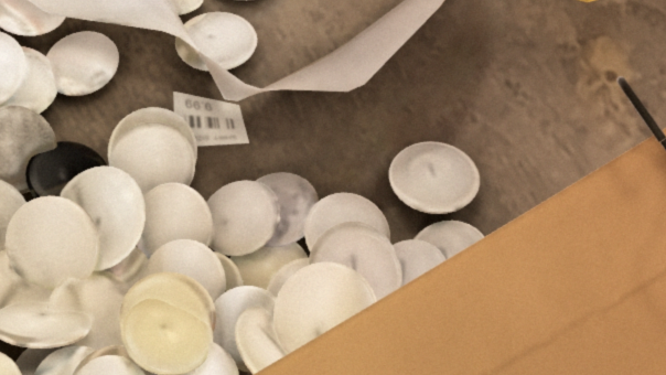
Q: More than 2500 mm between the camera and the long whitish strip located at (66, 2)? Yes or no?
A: No
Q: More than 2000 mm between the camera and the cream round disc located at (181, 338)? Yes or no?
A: No
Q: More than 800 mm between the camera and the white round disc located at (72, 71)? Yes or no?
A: Yes
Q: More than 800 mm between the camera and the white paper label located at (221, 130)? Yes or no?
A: Yes
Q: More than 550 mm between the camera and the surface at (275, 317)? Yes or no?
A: Yes
